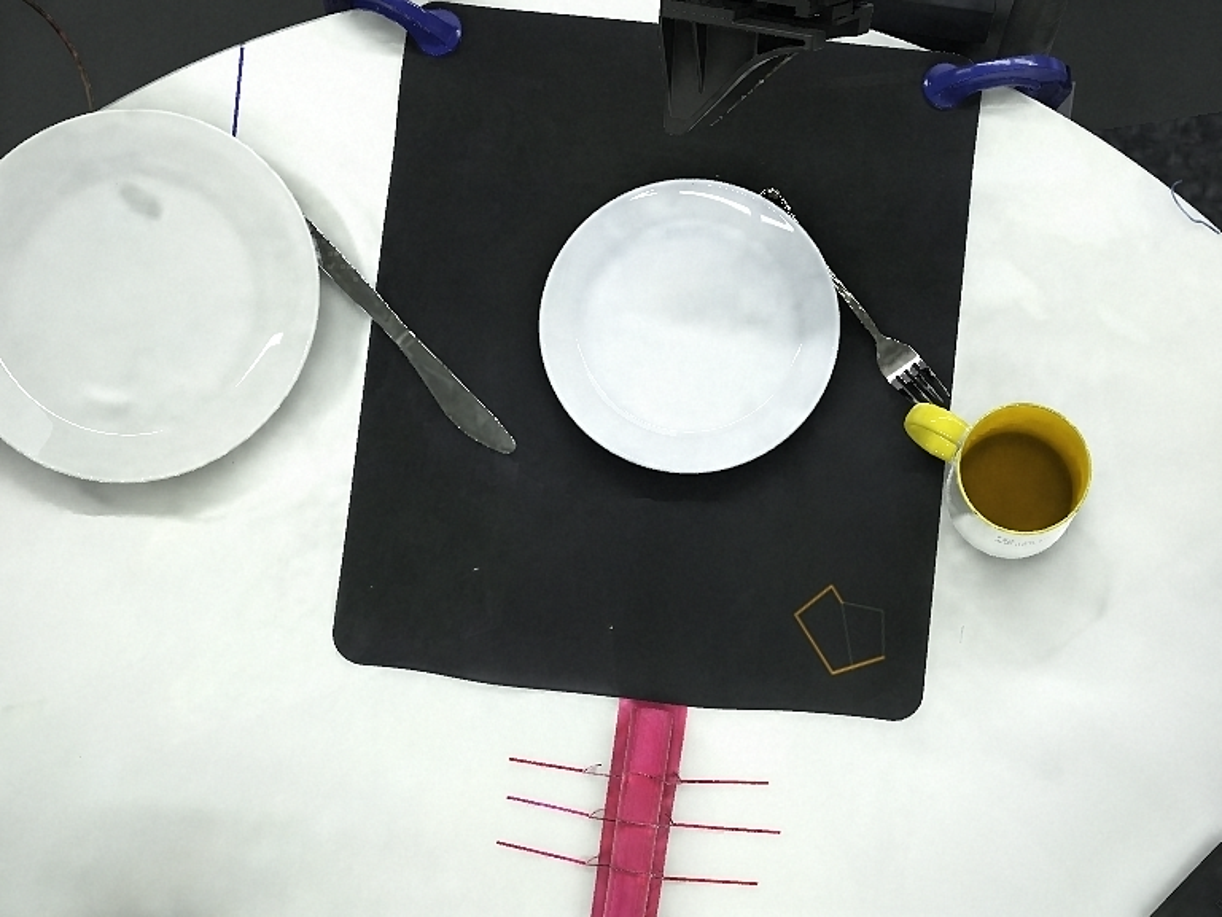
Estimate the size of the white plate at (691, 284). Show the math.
Actual span ~ 18.9 cm
Edge pixels: (539, 325), (839, 325)
Span in the image = 839 - 539 = 300 px
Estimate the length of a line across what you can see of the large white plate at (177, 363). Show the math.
Actual span ~ 23.8 cm
Edge pixels: (159, 110), (159, 479)
Span in the image = 479 - 110 = 369 px
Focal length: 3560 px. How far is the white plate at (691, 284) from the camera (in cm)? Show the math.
Depth = focal length * actual span / span in the image = 3560 * 18.9 / 300 = 224.3 cm
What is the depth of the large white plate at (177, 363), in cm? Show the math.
Depth = focal length * actual span / span in the image = 3560 * 23.8 / 369 = 229.6 cm
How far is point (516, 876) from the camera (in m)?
2.206
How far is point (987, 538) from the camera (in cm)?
218.4
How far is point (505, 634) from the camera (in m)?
2.230
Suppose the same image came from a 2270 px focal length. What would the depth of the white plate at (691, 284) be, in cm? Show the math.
Depth = focal length * actual span / span in the image = 2270 * 18.9 / 300 = 143.0 cm
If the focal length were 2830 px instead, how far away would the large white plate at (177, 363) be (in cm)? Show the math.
Depth = focal length * actual span / span in the image = 2830 * 23.8 / 369 = 182.5 cm
